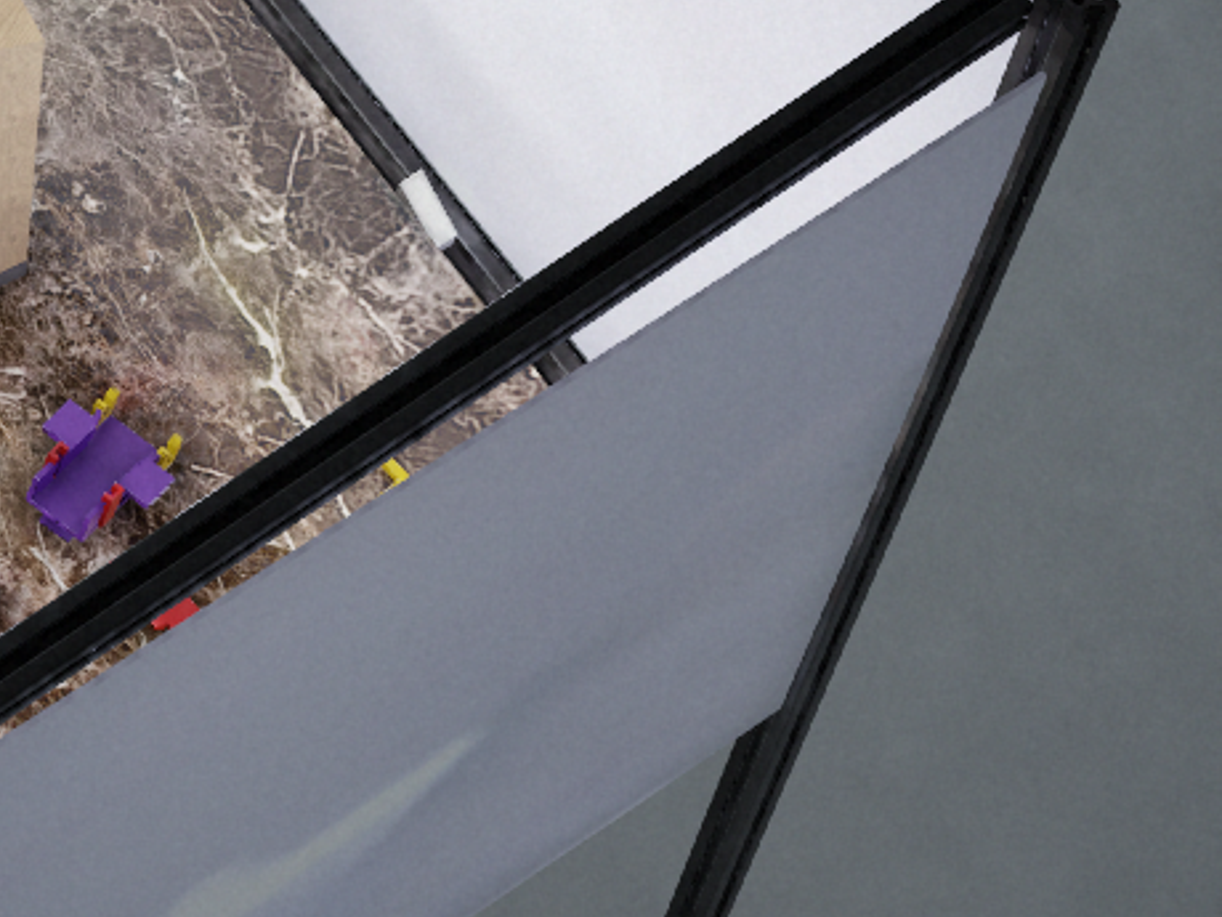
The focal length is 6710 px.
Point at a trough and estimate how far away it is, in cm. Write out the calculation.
Location: (120, 461)
Edges: (40, 522), (131, 430)
Apparent span = sqrt((131 - 40)^2 + (522 - 430)^2) = 129 px
Real span ≈ 8.6 cm
Depth = focal length * real span / apparent span = 6710 * 8.6 / 129 = 447.3 cm
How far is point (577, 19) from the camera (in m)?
4.055
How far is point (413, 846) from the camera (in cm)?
398.3
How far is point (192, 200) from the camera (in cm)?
438.7
